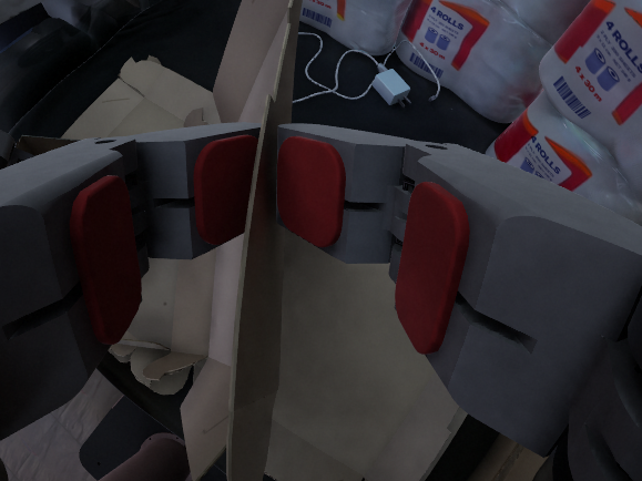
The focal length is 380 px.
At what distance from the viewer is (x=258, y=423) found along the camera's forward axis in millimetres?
119

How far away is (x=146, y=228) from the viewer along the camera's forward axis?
0.098m

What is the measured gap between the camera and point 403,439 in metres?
0.387

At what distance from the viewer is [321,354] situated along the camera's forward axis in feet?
1.344

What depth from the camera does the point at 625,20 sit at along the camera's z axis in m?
0.210

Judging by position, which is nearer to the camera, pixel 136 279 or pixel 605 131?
pixel 136 279

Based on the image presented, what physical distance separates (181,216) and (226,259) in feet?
0.702

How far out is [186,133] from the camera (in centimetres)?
10.2

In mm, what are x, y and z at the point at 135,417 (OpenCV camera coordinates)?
(-566, 557, 990)

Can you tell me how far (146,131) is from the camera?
0.459 metres

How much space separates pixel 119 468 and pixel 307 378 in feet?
2.031

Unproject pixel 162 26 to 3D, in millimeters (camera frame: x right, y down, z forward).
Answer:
(-254, -357, 516)

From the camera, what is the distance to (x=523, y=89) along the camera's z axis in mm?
461

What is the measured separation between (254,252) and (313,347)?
1.057 feet

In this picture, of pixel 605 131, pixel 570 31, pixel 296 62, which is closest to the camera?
pixel 570 31

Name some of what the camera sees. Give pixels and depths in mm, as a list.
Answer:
- tan cardboard box (203, 307): 373 mm

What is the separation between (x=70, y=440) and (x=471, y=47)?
5.673ft

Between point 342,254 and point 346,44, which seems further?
point 346,44
